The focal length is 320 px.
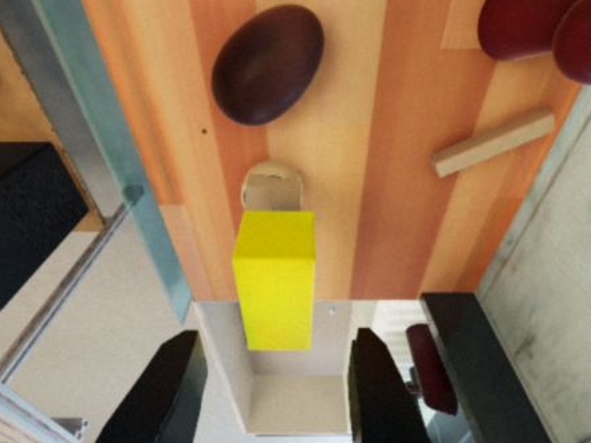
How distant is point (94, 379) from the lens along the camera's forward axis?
156.4 centimetres

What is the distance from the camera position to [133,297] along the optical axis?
1.154m

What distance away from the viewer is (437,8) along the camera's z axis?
0.475ft

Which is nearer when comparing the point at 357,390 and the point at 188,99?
the point at 357,390

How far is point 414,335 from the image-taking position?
292 mm

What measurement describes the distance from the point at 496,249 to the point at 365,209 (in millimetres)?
112

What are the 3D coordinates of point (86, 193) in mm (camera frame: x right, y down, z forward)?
(-427, -57, 664)

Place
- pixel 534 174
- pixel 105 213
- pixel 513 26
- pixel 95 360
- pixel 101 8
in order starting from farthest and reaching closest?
pixel 95 360 > pixel 105 213 > pixel 534 174 > pixel 101 8 > pixel 513 26

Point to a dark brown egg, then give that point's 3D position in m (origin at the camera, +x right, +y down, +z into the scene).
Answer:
[249,70], at (-0.018, -0.060, 0.128)

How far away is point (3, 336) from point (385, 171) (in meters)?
1.769

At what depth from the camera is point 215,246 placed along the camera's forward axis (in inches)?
9.55

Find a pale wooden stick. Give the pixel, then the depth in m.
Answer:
[475,151], 0.175 m

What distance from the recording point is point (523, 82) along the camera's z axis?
0.534 ft

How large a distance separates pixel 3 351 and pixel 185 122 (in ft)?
6.006

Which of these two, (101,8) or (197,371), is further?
(101,8)

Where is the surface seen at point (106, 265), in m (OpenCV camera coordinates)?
(-0.615, 0.146, 1.051)

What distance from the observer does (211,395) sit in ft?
5.440

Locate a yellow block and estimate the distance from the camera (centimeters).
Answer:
(275, 248), 11.1 centimeters

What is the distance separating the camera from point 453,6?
0.144 meters

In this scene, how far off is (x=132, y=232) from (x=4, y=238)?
0.464 m
